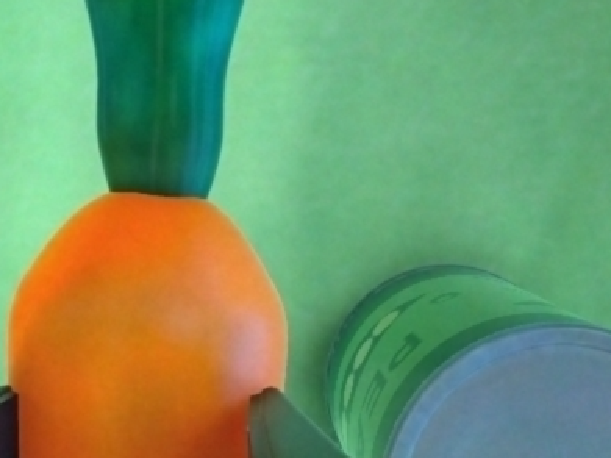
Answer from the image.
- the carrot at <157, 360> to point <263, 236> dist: 9 cm
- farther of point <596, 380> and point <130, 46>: Point <596, 380>
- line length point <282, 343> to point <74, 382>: 2 cm
